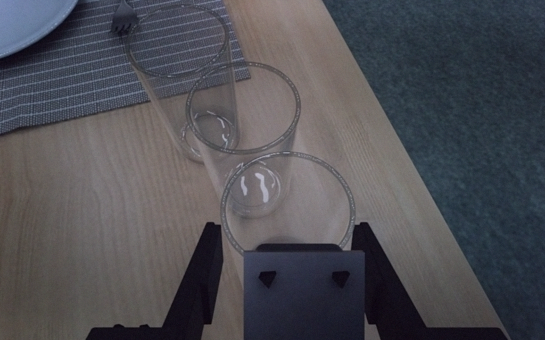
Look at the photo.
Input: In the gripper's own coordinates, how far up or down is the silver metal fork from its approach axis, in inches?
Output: Should be 3.7 inches up.
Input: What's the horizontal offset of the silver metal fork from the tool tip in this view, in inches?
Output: Something like 6.2 inches to the left.
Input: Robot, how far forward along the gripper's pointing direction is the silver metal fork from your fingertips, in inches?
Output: Close to 10.4 inches.
